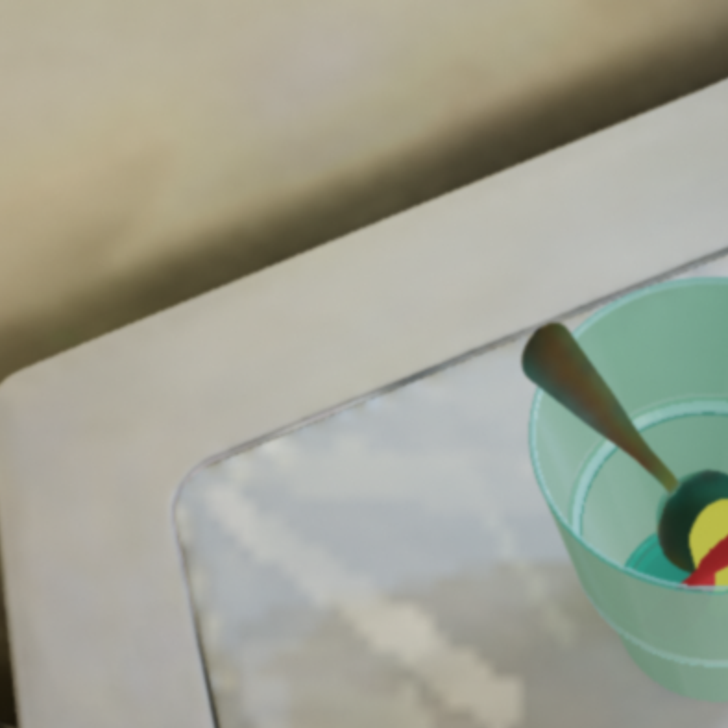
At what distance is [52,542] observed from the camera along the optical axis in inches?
18.24

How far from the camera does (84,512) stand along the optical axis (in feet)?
1.531

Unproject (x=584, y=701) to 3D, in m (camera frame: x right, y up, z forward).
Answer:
(0.076, -0.116, 0.359)

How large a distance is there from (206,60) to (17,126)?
8.7 centimetres

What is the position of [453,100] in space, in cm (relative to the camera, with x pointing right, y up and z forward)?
(4.5, 13.1, 53.3)

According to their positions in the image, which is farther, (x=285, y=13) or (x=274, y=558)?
(x=285, y=13)

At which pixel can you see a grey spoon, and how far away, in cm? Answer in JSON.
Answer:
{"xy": [579, 387], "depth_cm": 27.1}

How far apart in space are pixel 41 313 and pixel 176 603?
21.2 cm

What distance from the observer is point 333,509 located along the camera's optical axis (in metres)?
0.431

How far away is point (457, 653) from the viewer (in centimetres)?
38.2

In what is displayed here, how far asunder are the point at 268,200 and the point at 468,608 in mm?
255

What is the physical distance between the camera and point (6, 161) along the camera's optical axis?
49.1 centimetres

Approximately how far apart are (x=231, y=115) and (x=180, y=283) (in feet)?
0.380

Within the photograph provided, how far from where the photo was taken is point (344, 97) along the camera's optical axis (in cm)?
51.3

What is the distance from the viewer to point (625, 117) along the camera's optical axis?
0.575 metres

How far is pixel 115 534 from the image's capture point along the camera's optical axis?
1.498ft
